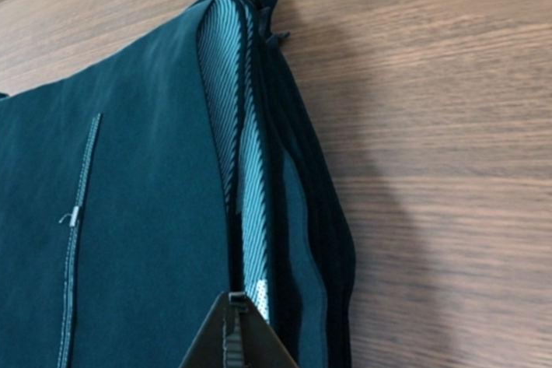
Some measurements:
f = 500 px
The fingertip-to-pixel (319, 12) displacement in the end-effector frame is 6 centimetres to the right, 2 centimetres up and 22 centimetres forward.
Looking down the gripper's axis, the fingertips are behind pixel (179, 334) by 7 centimetres.
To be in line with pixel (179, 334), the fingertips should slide 2 centimetres to the left.
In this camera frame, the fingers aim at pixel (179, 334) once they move down.
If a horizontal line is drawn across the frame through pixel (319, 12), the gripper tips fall below it.
